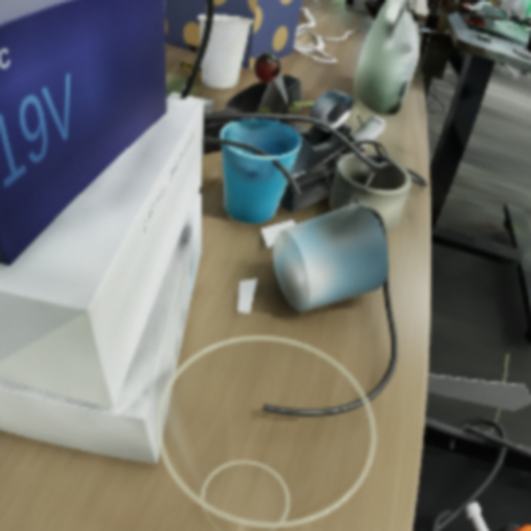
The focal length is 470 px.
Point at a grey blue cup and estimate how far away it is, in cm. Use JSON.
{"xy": [320, 252], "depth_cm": 35.3}
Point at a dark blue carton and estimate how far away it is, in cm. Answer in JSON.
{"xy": [28, 72], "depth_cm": 17.5}
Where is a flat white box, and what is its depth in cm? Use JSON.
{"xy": [172, 300], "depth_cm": 29.8}
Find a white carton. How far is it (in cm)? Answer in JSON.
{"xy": [48, 294], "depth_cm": 18.3}
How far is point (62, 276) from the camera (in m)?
0.19
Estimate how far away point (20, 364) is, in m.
0.21
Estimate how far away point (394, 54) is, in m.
0.70
